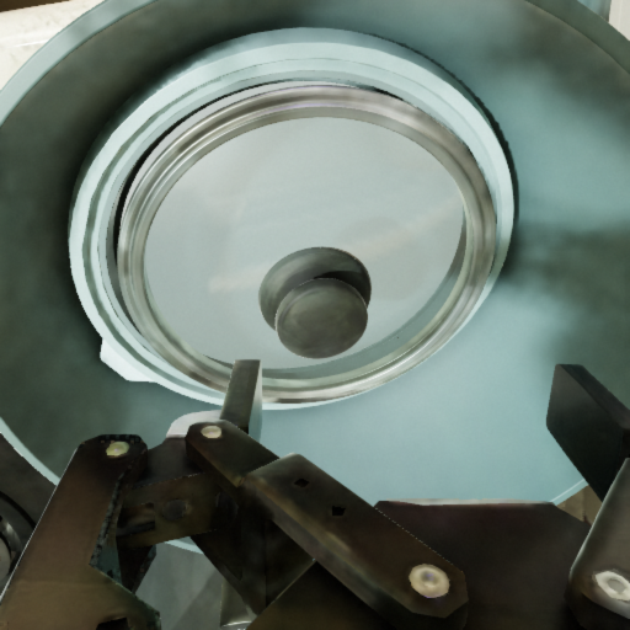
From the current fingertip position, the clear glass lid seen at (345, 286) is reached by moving 1.3 centimetres left, 0.6 centimetres up and 7.4 centimetres forward.
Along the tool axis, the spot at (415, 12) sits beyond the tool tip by 6.1 centimetres.
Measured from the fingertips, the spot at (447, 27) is 12.8 centimetres away.
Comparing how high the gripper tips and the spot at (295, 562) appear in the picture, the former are higher.
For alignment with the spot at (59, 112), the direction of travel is left.
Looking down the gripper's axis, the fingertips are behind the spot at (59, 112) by 4.7 centimetres.
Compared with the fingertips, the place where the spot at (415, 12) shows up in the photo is higher.
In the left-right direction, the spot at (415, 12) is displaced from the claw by 0.9 centimetres right.
